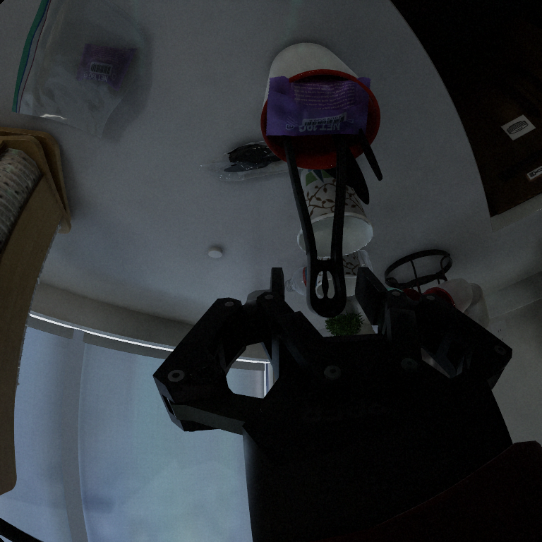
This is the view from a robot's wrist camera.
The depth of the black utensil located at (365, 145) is 162 mm.
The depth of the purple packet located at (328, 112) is 143 mm.
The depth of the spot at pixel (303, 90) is 136 mm.
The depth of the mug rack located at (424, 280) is 525 mm.
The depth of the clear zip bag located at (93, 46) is 138 mm.
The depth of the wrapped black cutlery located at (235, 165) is 305 mm.
